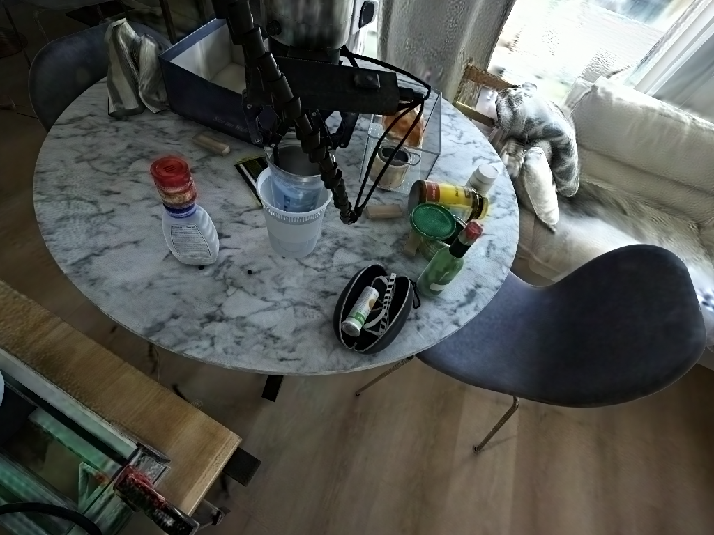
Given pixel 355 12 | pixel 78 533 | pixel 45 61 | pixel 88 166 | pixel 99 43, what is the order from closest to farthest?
pixel 355 12, pixel 78 533, pixel 88 166, pixel 45 61, pixel 99 43

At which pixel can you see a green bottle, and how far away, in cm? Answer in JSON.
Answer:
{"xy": [451, 261], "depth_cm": 51.7}

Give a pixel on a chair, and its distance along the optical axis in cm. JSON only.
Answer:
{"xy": [639, 348], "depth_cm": 68.5}

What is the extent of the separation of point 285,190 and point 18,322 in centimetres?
44.0

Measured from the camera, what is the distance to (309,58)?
302 millimetres

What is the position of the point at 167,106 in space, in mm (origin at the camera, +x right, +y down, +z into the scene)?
(-434, -369, 743)

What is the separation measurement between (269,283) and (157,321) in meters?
0.173

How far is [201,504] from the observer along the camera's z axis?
47.8cm

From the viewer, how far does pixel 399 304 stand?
1.854ft

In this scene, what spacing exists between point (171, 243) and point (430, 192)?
46.6 cm

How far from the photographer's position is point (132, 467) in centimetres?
38.1

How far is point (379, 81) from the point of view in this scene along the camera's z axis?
0.305 meters

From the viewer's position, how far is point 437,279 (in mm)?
548

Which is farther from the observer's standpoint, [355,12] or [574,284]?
[574,284]

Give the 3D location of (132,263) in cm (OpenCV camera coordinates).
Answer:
(-36.7, -0.6, 52.9)

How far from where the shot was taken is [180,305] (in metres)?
0.506

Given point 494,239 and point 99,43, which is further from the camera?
point 99,43

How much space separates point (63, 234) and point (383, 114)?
563mm

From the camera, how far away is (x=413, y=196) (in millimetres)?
680
